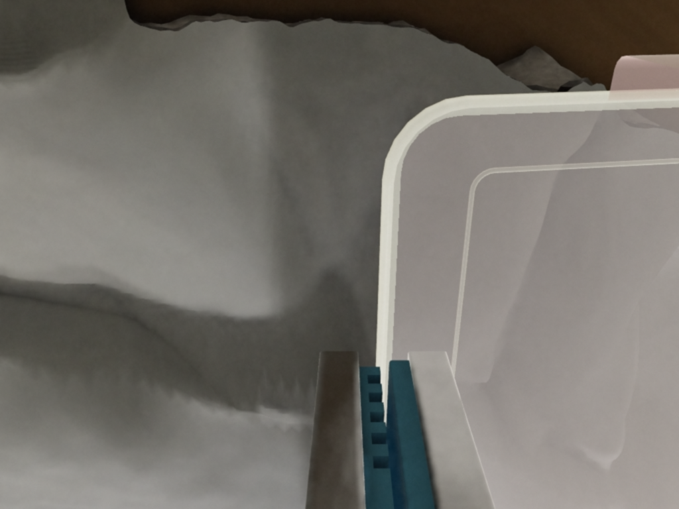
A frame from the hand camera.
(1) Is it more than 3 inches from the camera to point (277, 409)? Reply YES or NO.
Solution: YES
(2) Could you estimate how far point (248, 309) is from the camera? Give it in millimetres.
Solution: Approximately 155 millimetres
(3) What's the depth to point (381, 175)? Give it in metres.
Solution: Approximately 0.153 metres
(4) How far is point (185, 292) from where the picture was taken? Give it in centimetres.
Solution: Approximately 15.0 centimetres
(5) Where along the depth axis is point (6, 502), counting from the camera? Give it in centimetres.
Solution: Approximately 15.0 centimetres
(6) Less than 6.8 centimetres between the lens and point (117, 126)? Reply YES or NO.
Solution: NO
